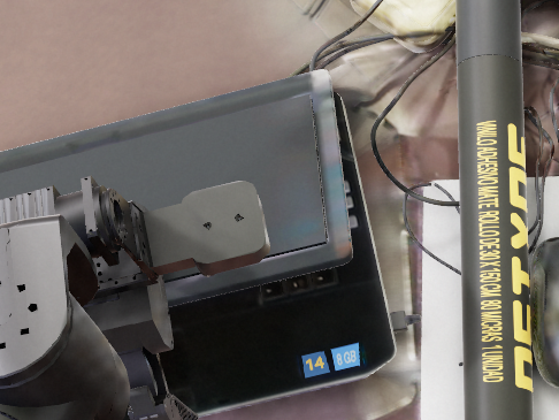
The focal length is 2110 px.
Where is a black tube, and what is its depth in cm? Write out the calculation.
Pixel: (503, 249)
Opposite edges: (461, 258), (527, 257)
Size in pixels = √((527 − 461)² + (258 − 257)²) = 66 px
Physical size ≈ 4.8 cm
Depth = focal length × physical size / size in pixels = 2110 × 4.8 / 66 = 153.5 cm
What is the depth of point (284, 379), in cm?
155.5
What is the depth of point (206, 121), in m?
1.618
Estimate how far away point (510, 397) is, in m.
1.488
